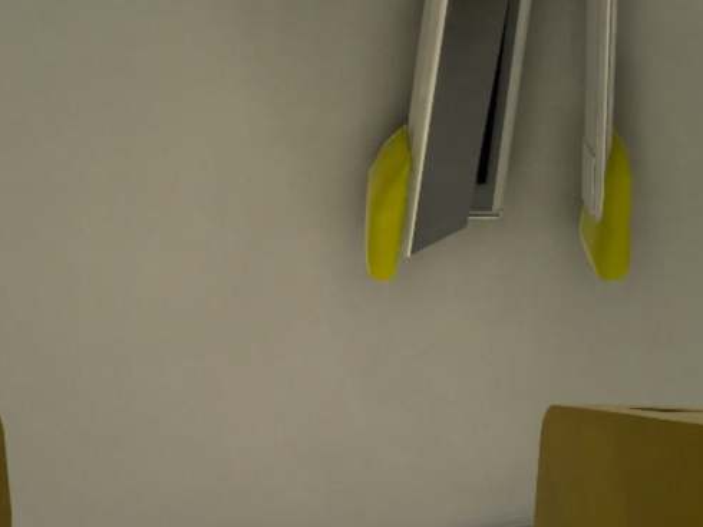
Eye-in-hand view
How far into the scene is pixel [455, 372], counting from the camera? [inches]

7.4 inches

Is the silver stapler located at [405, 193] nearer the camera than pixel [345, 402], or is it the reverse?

the silver stapler located at [405, 193]

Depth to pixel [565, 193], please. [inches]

6.5 inches

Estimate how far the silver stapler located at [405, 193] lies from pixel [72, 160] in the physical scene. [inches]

2.2 inches

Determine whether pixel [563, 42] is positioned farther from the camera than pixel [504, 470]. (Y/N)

N

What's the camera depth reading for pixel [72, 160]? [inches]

6.2 inches

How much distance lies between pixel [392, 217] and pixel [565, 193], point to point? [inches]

1.4 inches

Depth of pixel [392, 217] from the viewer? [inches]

5.8 inches

